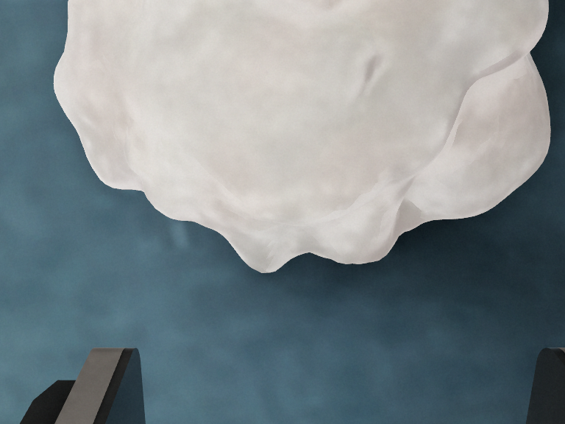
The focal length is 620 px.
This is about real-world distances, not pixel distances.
measured distance the point at <304, 399> to the point at <356, 266>: 4.6cm
the point at <302, 198> z-depth: 12.2cm
larger camera distance the point at <404, 161> or the point at <499, 319>: the point at <499, 319>
depth of the point at <553, 123>: 19.8cm
depth to the point at <356, 266>: 19.8cm
